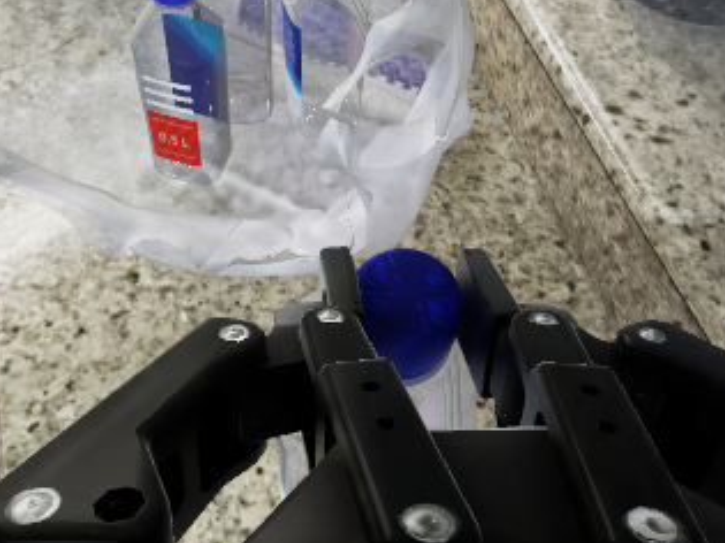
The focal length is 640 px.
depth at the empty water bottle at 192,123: 49 cm
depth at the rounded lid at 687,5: 51 cm
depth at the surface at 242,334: 11 cm
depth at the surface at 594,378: 10 cm
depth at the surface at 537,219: 58 cm
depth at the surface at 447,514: 7 cm
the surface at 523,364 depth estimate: 11 cm
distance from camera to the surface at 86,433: 9 cm
